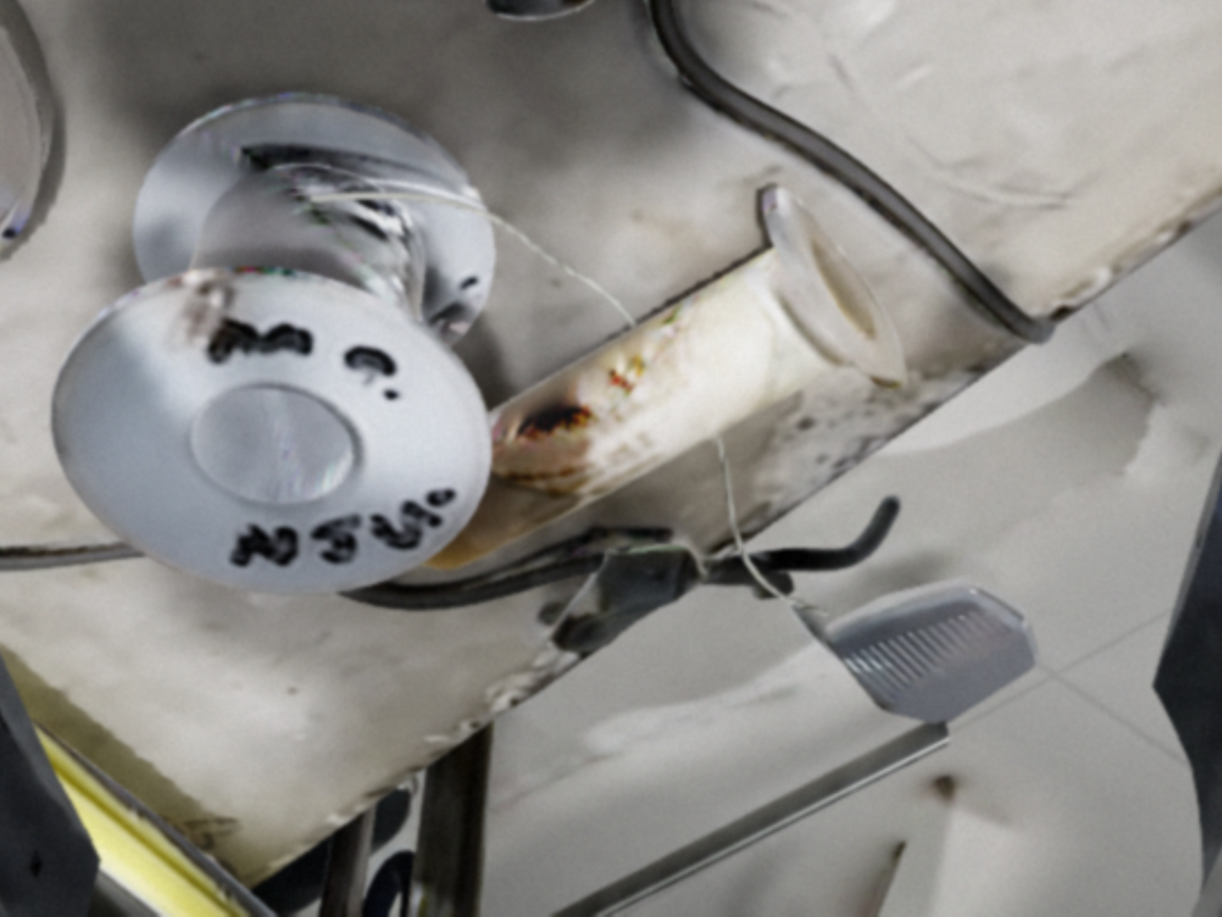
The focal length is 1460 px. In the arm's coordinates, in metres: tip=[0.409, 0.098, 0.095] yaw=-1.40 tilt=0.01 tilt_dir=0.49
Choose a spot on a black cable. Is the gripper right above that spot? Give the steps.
Black cable: pixel (661, 7)
Where the gripper would land: (569, 32)
Error right in the image ~ 0.011 m
Error up in the image ~ 0.004 m
Image right, in the arm's axes = (cos(yaw), sin(yaw)) = (cos(-1.40), sin(-1.40)) = (0.170, -0.985)
Image up, in the arm's axes = (-sin(yaw), cos(yaw)) = (0.985, 0.170)
Move = error right * image right + error up * image up = 0.011 * (0.170, -0.985) + 0.004 * (0.985, 0.170) = (0.006, -0.010) m
Goal = tip + move = (0.409, 0.098) + (0.006, -0.010) = (0.415, 0.088) m
Distance to move = sqrt(0.006**2 + (-0.010)**2) = 0.012 m
Lined up (within 0.02 m)? 0.012 < 0.02, so yes
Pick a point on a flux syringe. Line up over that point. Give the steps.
Flux syringe: pixel (585, 459)
Where the gripper would land: (569, 32)
Error right in the image ~ -0.001 m
Error up in the image ~ -0.056 m
Image right, in the arm's axes = (cos(yaw), sin(yaw)) = (cos(-1.40), sin(-1.40)) = (0.170, -0.985)
Image up, in the arm's axes = (-sin(yaw), cos(yaw)) = (0.985, 0.170)
Move = error right * image right + error up * image up = -0.001 * (0.170, -0.985) + (-0.056) * (0.985, 0.170) = (-0.055, -0.009) m
Goal = tip + move = (0.409, 0.098) + (-0.055, -0.009) = (0.354, 0.089) m
Distance to move = sqrt((-0.055)**2 + (-0.009)**2) = 0.056 m
Lined up already (within 0.02 m)? 0.056 >= 0.02, so no
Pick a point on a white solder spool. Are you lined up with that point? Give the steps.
White solder spool: pixel (311, 210)
Where the gripper would land: (569, 32)
Error right in the image ~ -0.034 m
Error up in the image ~ -0.015 m
Image right, in the arm's axes = (cos(yaw), sin(yaw)) = (cos(-1.40), sin(-1.40)) = (0.170, -0.985)
Image up, in the arm's axes = (-sin(yaw), cos(yaw)) = (0.985, 0.170)
Move = error right * image right + error up * image up = -0.034 * (0.170, -0.985) + (-0.015) * (0.985, 0.170) = (-0.021, 0.031) m
Goal = tip + move = (0.409, 0.098) + (-0.021, 0.031) = (0.388, 0.129) m
Distance to move = sqrt((-0.021)**2 + 0.031**2) = 0.037 m
Lined up (within 0.02 m)? 0.037 >= 0.02, so no
